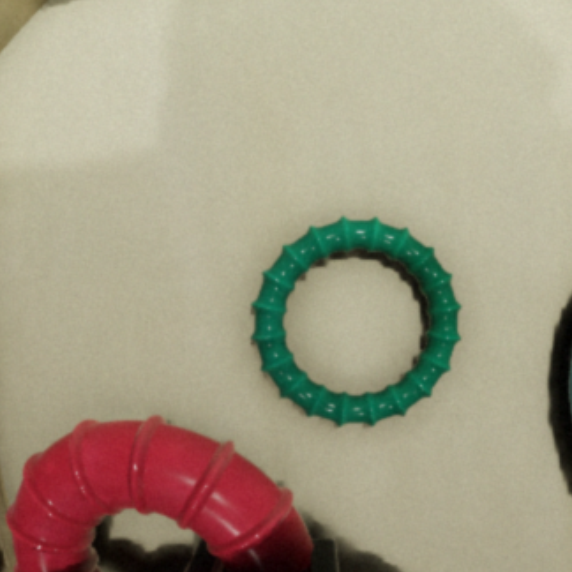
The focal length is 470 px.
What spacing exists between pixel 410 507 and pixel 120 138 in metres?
0.159

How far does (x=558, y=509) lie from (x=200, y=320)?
14.6 cm

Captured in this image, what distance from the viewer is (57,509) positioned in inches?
4.20

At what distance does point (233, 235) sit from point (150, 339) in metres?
0.043

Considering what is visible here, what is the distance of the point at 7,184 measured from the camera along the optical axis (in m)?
0.150

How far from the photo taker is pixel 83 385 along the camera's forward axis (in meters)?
0.148

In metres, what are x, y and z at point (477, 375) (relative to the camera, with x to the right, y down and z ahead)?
(0.062, 0.030, 0.142)

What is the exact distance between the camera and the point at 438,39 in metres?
0.144

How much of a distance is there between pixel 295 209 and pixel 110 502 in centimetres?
10.2

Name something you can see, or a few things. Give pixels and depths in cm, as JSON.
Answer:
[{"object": "dark green ring", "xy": [380, 408], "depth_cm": 13.2}, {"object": "red ring", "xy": [126, 477], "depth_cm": 10.6}]

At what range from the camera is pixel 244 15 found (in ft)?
0.483

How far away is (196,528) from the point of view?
0.107 metres

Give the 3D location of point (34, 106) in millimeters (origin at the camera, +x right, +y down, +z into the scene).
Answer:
(-96, -65, 151)

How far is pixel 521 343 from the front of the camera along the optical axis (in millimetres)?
141

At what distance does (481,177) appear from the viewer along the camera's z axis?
143 mm
